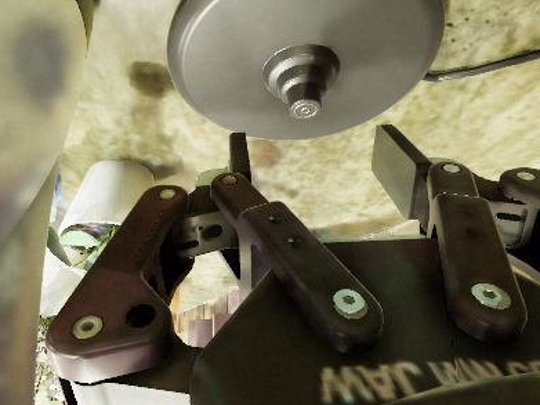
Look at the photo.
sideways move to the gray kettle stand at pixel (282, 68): Left: 0.3 centimetres.
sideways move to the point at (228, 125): Left: 3.3 centimetres.
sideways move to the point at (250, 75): Left: 2.0 centimetres.
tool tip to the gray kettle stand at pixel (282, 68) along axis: 7.0 centimetres.
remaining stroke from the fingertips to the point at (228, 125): 10.9 centimetres.
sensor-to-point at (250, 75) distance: 24.0 centimetres.
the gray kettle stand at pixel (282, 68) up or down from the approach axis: Up.
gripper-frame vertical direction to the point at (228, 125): Down.
